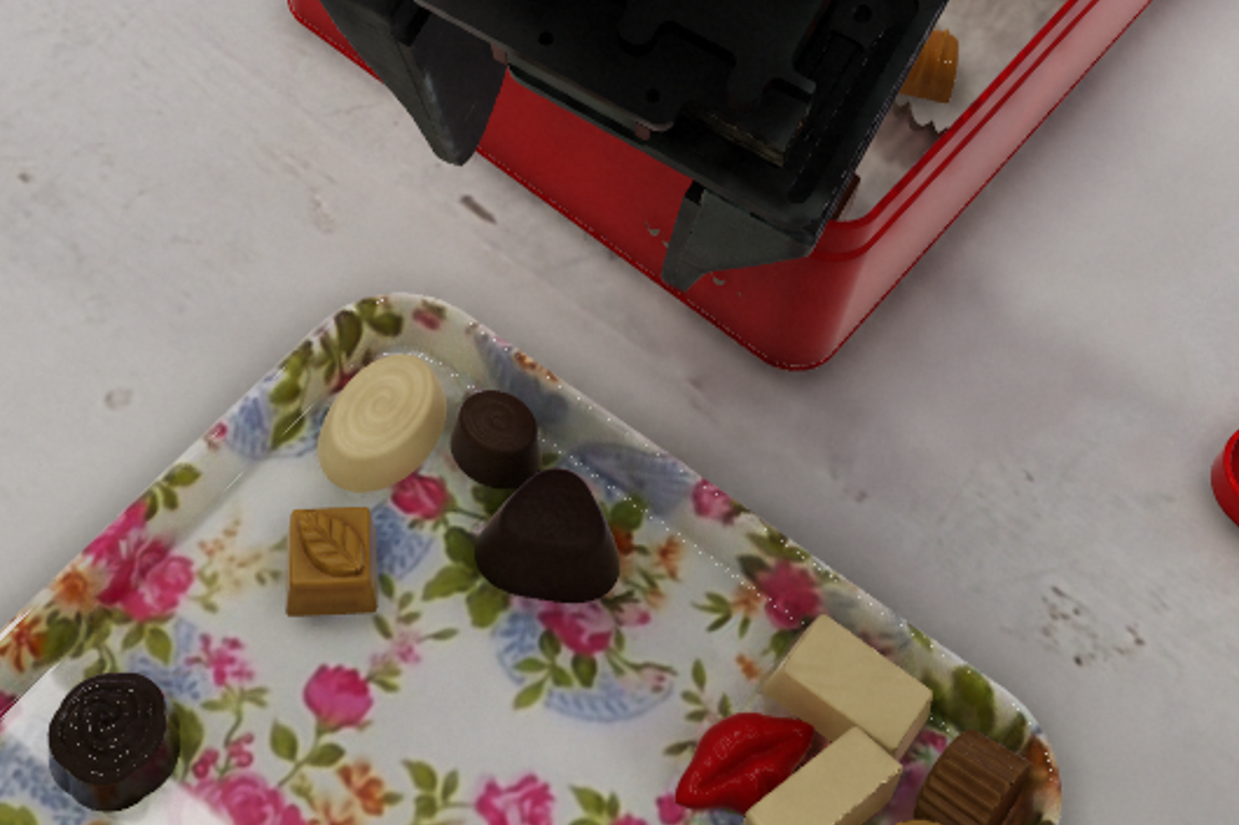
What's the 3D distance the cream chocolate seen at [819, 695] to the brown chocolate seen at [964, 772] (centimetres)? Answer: Approximately 3.6 cm.
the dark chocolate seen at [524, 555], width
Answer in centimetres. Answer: Maybe 3.3 cm.
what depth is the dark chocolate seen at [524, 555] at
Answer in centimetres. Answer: The dark chocolate seen at [524, 555] sits about 42.3 cm away.
